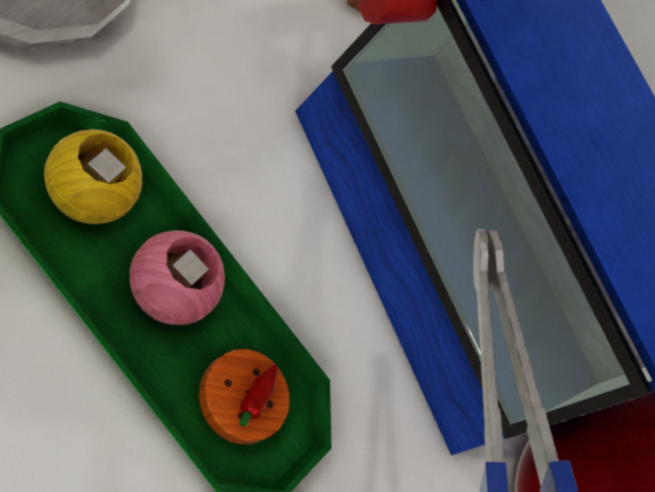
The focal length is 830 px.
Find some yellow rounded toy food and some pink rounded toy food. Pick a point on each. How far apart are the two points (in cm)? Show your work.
Yellow rounded toy food: pixel (73, 198), depth ≈ 30.2 cm
Pink rounded toy food: pixel (152, 287), depth ≈ 30.2 cm
Offset across the image ≈ 4.3 cm
Depth offset = 30.2 - 30.2 = 0.0 cm
Total distance = √(offset across the image² + depth offset²) = √(4.3² + 0.0²) = 4.3 cm
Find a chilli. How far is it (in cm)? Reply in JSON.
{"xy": [257, 397], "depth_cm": 31.2}
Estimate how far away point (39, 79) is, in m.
0.343
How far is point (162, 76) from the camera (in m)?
0.376
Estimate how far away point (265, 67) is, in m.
0.411
